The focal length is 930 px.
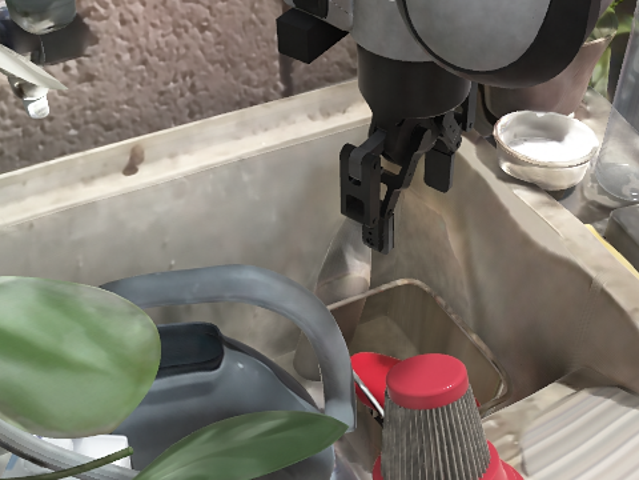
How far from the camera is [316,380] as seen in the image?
2.947 ft

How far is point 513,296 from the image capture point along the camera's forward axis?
740mm

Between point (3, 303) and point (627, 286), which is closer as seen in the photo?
point (3, 303)

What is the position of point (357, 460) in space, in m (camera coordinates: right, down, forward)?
(0.034, 0.197, 0.831)

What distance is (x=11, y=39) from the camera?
1.455ft

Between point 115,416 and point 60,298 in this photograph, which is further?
point 60,298

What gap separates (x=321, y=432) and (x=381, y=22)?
0.844 feet

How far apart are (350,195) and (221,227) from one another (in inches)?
7.60

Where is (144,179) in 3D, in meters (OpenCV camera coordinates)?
(-0.137, -0.047, 0.733)

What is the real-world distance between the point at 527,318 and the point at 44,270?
1.239ft

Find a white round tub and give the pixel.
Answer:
(561,146)

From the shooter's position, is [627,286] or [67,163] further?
[67,163]

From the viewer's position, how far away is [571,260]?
2.149ft

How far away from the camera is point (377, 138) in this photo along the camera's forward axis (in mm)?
606

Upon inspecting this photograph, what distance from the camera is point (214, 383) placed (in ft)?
2.15

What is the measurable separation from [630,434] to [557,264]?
13.8 cm

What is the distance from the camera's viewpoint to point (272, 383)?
2.264 ft

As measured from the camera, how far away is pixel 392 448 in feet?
1.73
